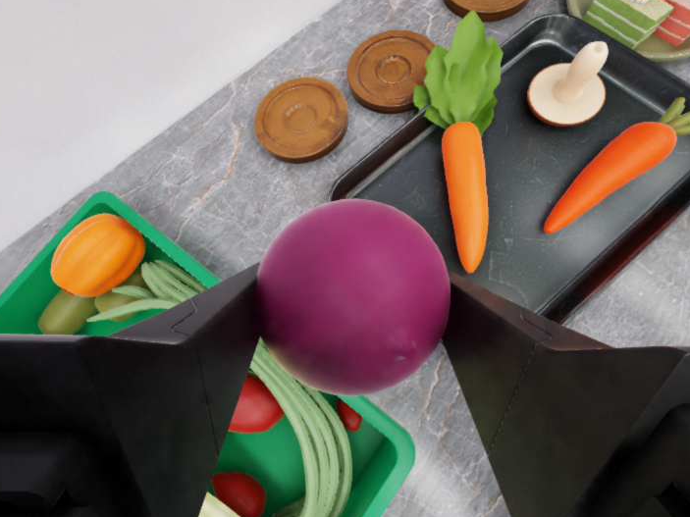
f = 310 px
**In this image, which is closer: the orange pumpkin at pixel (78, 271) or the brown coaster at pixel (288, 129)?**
The orange pumpkin.

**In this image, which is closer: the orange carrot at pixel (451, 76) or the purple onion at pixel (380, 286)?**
The purple onion.

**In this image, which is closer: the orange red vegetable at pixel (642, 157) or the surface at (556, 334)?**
The surface at (556, 334).

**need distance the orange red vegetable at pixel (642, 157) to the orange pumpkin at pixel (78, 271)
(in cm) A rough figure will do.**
50 centimeters.

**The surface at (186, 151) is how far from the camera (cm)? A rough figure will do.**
38 centimeters.

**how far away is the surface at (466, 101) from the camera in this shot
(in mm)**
304 millimeters.

